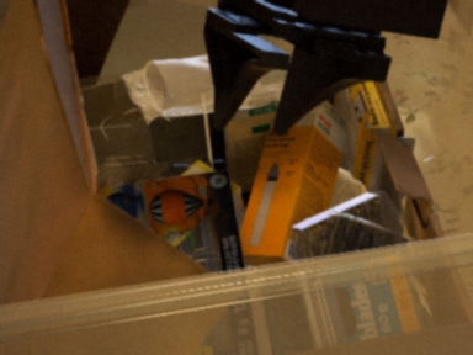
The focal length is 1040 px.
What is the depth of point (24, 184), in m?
0.66
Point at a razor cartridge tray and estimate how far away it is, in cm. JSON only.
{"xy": [307, 236], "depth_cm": 77.4}
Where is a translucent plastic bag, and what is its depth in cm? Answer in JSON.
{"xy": [191, 90], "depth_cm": 80.0}
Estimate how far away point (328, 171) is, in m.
0.83
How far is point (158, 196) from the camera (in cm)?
82.1
